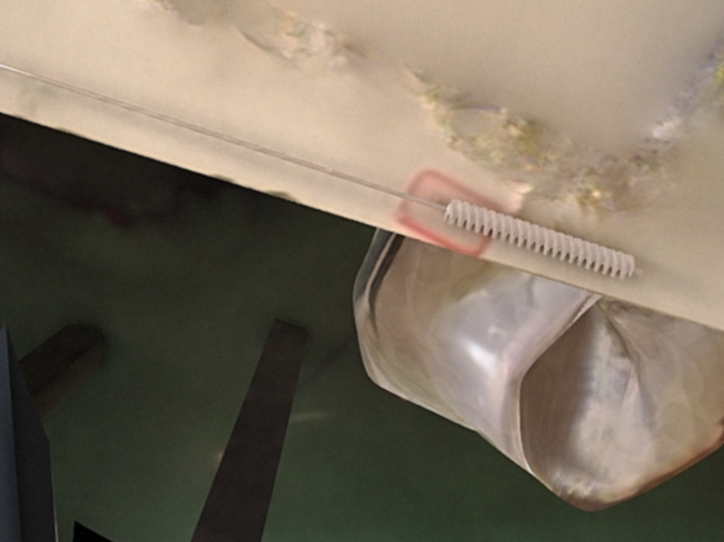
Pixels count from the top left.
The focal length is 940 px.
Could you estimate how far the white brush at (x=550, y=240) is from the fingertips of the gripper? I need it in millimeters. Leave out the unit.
264

